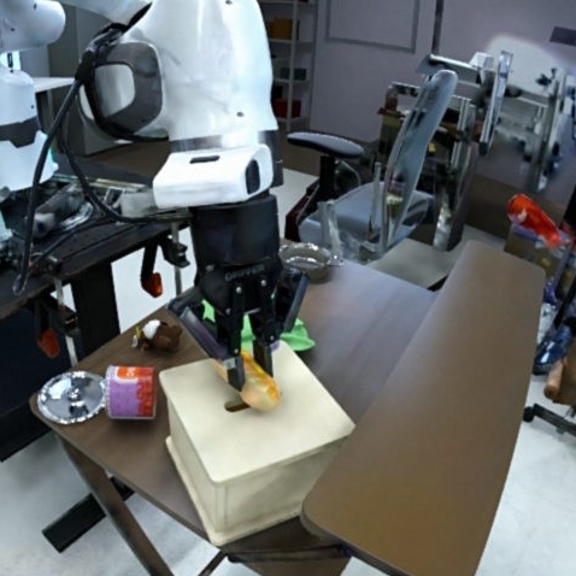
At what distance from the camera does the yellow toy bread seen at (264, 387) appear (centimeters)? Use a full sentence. The distance from the camera to the yellow toy bread seen at (264, 387) is 42 cm.
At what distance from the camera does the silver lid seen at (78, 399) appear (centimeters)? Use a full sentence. The distance from the camera to the silver lid seen at (78, 399) is 56 cm.
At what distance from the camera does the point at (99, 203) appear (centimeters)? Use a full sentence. The distance from the camera to the point at (99, 203) is 32 cm.
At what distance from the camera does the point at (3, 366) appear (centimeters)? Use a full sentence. The distance from the camera to the point at (3, 366) is 121 cm.
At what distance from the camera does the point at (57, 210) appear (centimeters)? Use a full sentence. The distance from the camera to the point at (57, 210) is 79 cm.
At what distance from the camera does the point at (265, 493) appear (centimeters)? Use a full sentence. The distance from the camera to the point at (265, 493) is 42 cm.
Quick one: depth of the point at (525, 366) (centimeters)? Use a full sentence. From the viewpoint of this photo, the point at (525, 366) is 51 cm away.
